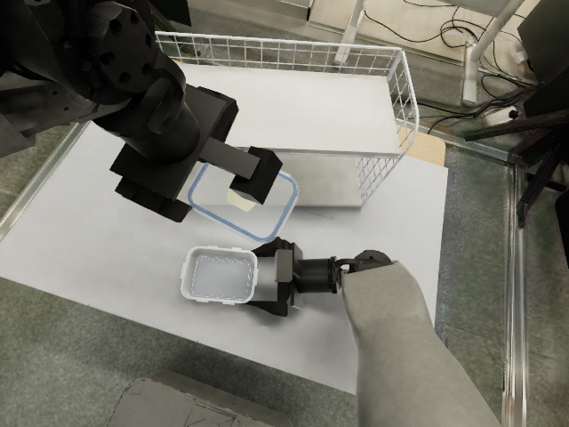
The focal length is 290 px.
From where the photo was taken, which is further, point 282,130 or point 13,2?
point 282,130

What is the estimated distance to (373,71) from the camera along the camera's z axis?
165.7cm

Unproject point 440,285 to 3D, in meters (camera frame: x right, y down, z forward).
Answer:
(0.656, 0.301, 1.220)

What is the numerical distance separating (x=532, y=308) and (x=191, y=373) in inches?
54.61

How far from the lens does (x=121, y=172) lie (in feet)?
0.842

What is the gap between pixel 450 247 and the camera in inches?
50.65

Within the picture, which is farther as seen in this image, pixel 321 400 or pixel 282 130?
pixel 321 400

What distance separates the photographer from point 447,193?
1.391m

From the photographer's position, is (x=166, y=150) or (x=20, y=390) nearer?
(x=166, y=150)

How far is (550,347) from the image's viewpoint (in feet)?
3.803

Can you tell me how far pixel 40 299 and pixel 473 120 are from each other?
2.161 metres

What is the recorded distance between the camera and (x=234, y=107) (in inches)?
11.45

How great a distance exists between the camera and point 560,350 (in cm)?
115.7

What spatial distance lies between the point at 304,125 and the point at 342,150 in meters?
0.068

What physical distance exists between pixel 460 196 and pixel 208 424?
4.516 feet

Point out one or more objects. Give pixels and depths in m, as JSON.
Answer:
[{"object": "translucent food container", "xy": [202, 274], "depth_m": 0.534}]

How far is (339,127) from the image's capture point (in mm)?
434

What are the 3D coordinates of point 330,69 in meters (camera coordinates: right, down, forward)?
(0.258, -0.809, 1.636)
